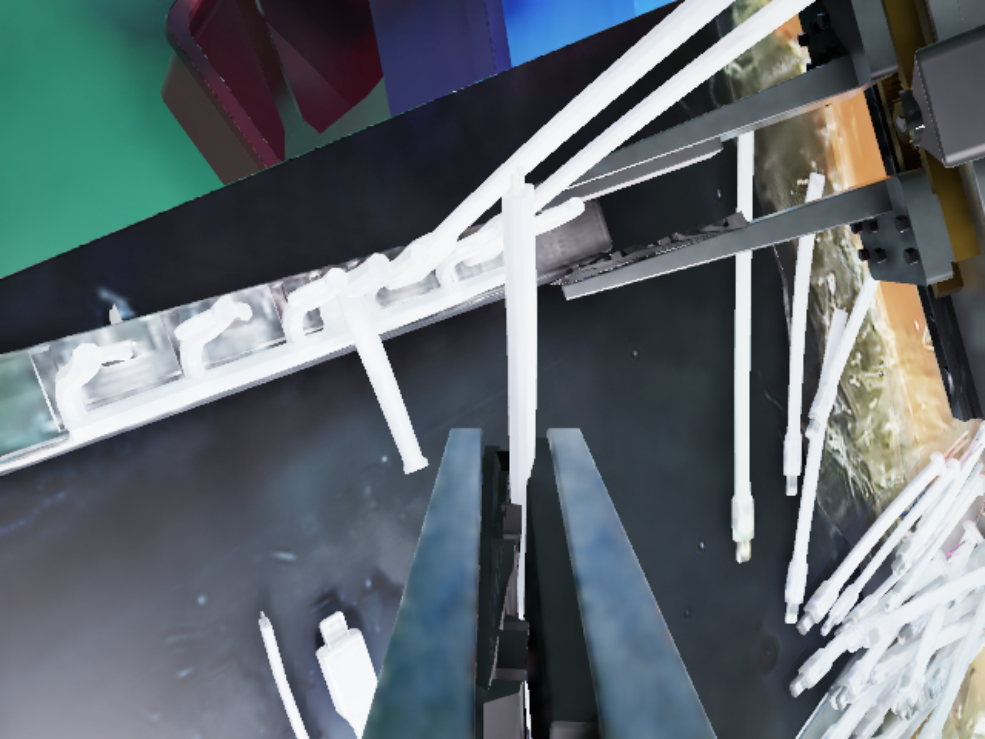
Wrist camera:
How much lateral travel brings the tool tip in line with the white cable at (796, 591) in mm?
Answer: 112mm right.
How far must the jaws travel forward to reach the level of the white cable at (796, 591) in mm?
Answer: 177mm.
